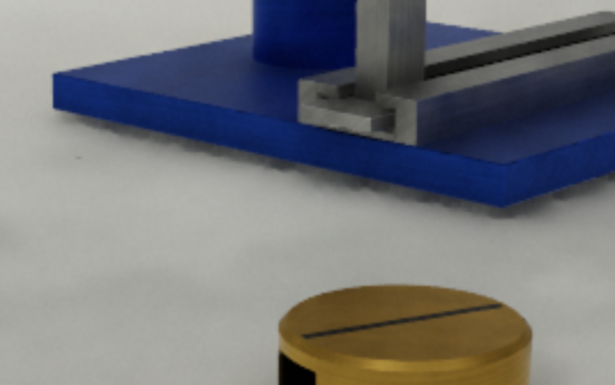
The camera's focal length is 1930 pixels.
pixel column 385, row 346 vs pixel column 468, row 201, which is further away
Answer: pixel column 468, row 201
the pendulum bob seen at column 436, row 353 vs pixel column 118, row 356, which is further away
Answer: pixel column 118, row 356
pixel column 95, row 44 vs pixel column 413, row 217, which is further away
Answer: pixel column 95, row 44
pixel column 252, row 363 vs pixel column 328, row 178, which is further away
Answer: pixel column 328, row 178
